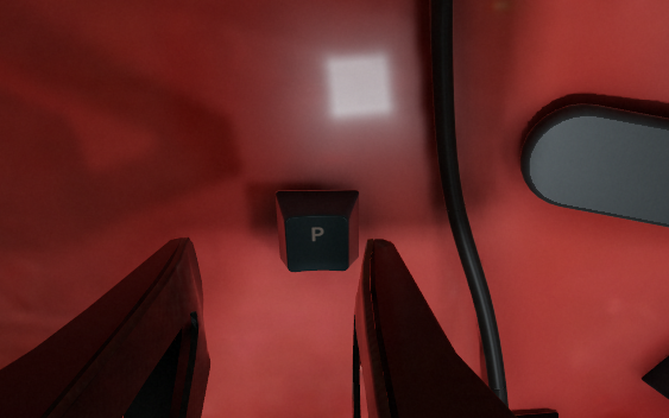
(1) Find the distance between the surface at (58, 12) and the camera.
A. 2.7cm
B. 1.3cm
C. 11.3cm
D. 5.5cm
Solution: C
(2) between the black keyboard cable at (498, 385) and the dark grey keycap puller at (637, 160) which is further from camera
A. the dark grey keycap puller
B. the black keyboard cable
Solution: B
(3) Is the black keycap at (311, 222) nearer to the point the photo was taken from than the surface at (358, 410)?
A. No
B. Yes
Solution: A
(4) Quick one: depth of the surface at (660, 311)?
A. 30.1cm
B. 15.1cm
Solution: B
